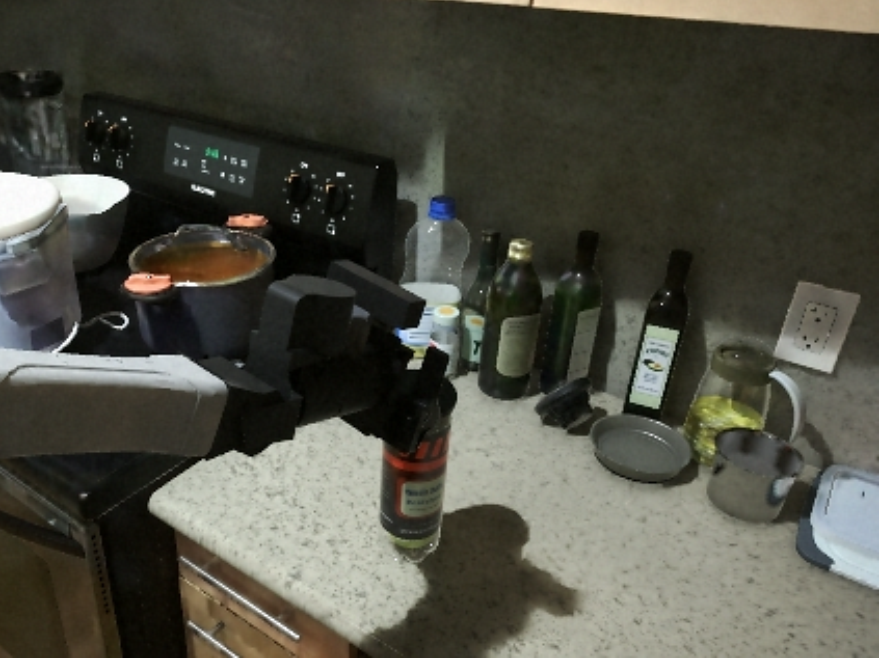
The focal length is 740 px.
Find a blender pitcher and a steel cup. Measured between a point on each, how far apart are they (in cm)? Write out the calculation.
Blender pitcher: at (28, 117), depth ≈ 156.5 cm
Steel cup: at (749, 480), depth ≈ 90.5 cm
Offset in the image plane ≈ 131.9 cm
Depth offset = 156.5 - 90.5 = 66.0 cm
Total distance = √(offset in the image plane² + depth offset²) = √(131.9² + 66.0²) = 147.5 cm
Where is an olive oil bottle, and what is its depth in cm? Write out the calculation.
Location: (512, 341)
Edges: (484, 326), (537, 334)
Size in pixels = √((537 - 484)² + (334 - 326)²) = 54 px
Real size ≈ 8.0 cm
Depth = focal length × real size / size in pixels = 740 × 8.0 / 54 = 109.6 cm
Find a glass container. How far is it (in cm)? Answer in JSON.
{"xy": [734, 376], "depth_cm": 96.5}
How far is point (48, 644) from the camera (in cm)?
114.1
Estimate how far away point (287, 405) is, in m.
0.553
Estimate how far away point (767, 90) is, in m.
0.906
